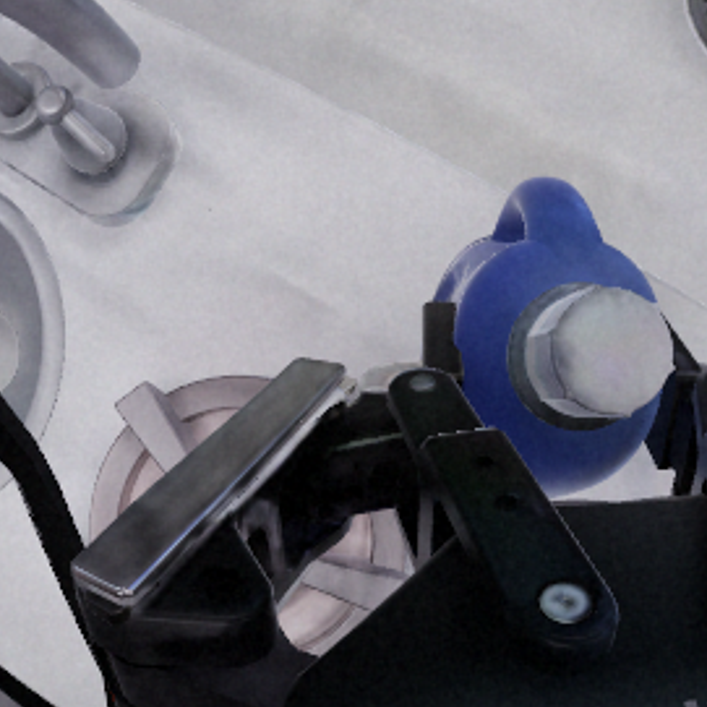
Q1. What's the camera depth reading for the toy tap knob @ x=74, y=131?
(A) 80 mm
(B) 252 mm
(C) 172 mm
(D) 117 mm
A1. (B) 252 mm

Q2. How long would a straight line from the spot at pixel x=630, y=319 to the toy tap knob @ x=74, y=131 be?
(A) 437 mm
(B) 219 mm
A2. (B) 219 mm

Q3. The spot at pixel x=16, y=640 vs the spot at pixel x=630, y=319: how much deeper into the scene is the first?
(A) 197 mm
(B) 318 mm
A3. (A) 197 mm

